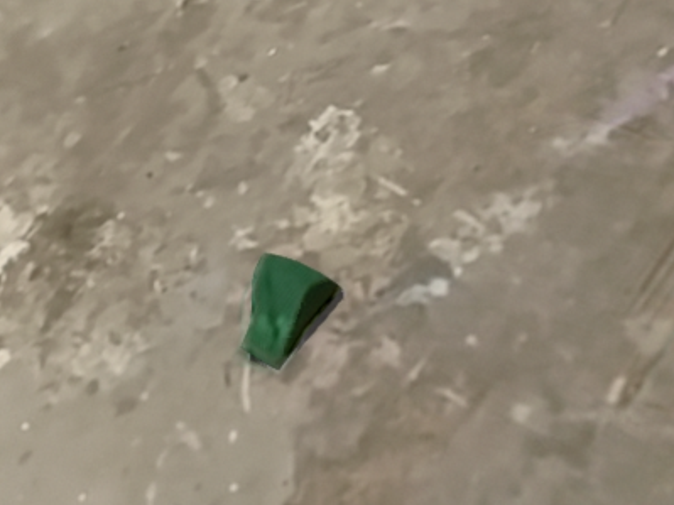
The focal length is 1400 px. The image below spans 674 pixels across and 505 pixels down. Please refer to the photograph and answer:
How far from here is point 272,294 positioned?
71.5 centimetres

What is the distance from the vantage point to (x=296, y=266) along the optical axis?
721 millimetres

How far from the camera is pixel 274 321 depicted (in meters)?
0.712

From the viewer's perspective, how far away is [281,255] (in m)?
0.728
